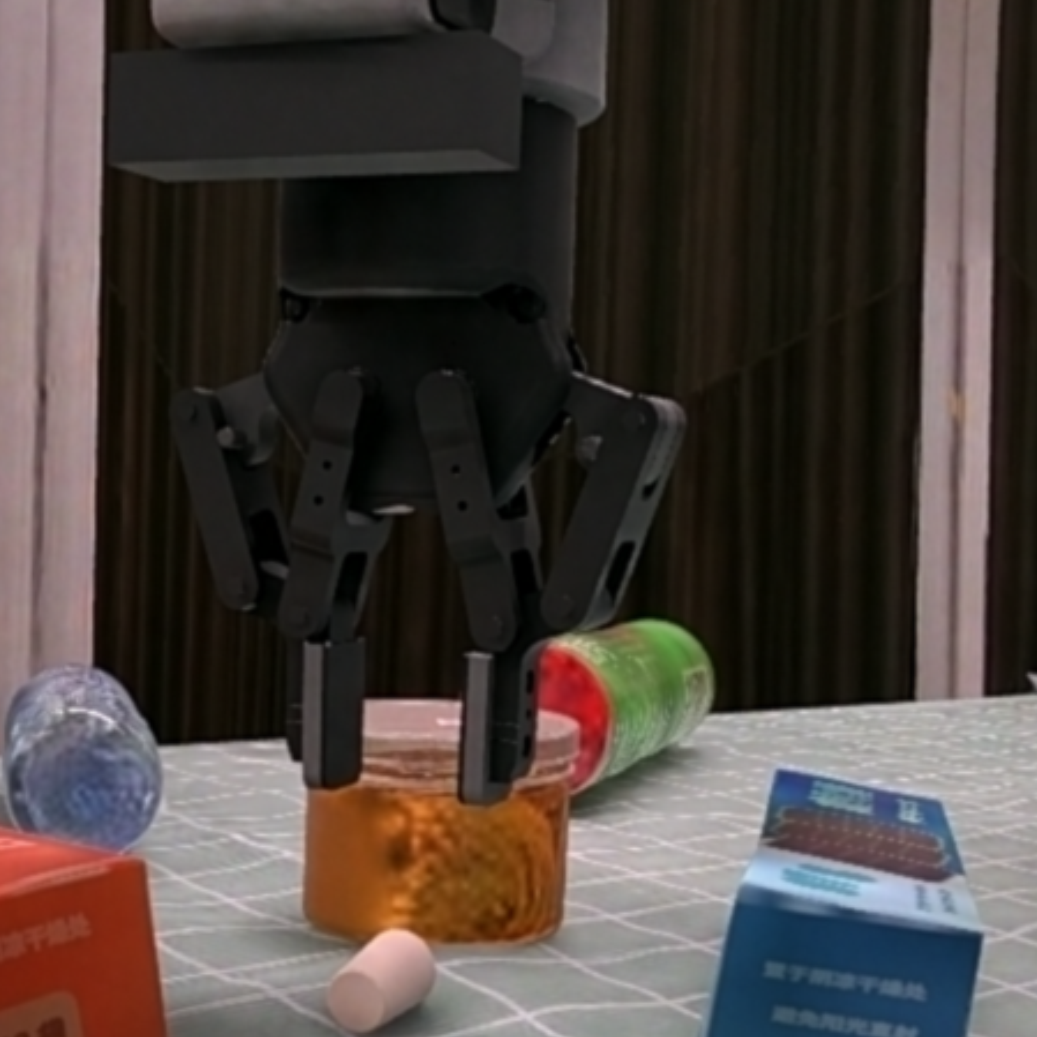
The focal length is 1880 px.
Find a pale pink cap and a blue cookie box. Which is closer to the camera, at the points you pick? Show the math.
Pale pink cap: at (382, 987), depth ≈ 44.9 cm
Blue cookie box: at (791, 985), depth ≈ 38.7 cm
Compare the depths: 38.7 < 44.9
Answer: blue cookie box
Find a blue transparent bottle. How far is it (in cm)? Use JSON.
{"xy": [54, 742], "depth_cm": 61.6}
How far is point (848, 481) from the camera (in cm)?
140.9
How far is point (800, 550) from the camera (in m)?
1.417
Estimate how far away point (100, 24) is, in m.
1.049
